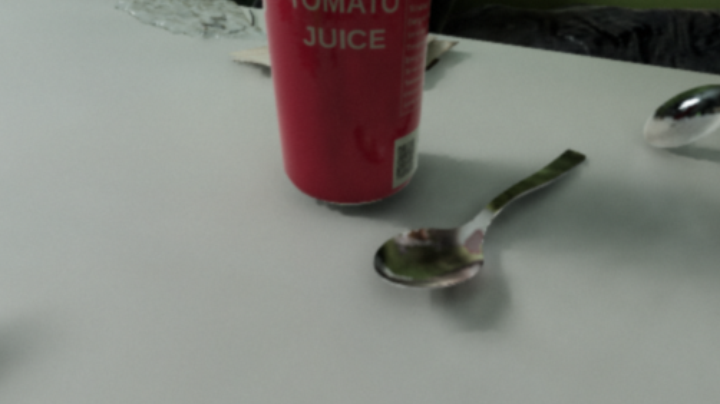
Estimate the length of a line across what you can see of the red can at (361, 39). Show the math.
Actual span ≈ 6.1 cm
Opposite edges: (266, 32), (427, 45)
Span in the image = sqrt((427 - 266)^2 + (45 - 32)^2) = 162 px
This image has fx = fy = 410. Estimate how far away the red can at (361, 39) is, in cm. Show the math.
Depth = focal length * actual span / span in the image = 410 * 6.1 / 162 = 15.4 cm
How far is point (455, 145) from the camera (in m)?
0.245
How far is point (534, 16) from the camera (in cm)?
79.1
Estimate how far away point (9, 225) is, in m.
0.164
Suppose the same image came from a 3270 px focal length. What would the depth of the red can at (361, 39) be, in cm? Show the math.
Depth = focal length * actual span / span in the image = 3270 * 6.1 / 162 = 123.1 cm
